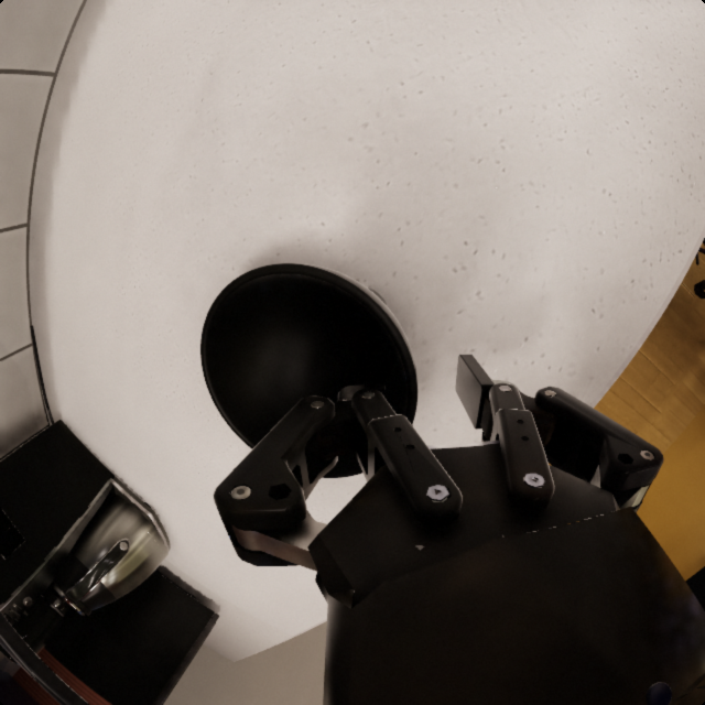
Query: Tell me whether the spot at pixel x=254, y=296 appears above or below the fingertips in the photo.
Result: Above
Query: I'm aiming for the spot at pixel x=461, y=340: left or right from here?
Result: Right
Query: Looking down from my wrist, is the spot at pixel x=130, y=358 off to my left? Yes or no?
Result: Yes
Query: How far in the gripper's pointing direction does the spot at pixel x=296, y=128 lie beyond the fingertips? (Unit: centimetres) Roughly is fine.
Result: 6cm
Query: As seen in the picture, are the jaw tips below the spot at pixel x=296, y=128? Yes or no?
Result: Yes
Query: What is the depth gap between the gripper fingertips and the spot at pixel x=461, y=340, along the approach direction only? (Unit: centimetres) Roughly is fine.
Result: 3cm
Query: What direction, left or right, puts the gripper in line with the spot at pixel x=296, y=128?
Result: Left
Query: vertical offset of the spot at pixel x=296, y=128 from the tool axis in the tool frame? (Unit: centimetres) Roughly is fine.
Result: 13cm up
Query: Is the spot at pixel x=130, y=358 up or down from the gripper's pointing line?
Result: Down
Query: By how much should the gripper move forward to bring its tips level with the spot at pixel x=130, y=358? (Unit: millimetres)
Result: 117mm
